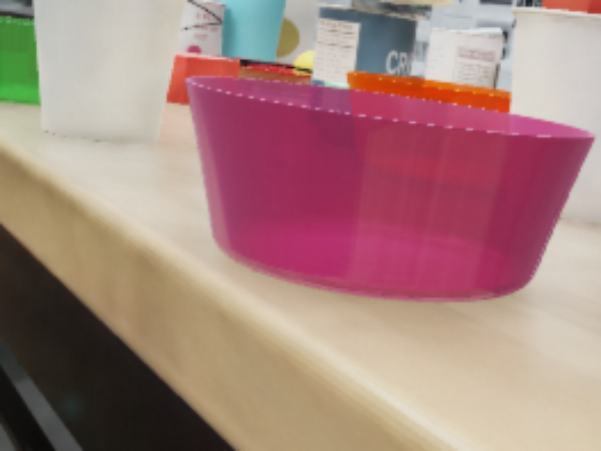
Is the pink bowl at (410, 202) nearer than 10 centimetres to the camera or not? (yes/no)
No.
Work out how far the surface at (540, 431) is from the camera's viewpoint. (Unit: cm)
17.8
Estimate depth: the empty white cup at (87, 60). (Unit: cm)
49.8
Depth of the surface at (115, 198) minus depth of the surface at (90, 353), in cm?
-5.8
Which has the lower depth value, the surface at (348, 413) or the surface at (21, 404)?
surface at (348, 413)
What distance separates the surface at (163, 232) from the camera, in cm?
31.6
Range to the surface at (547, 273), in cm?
31.6
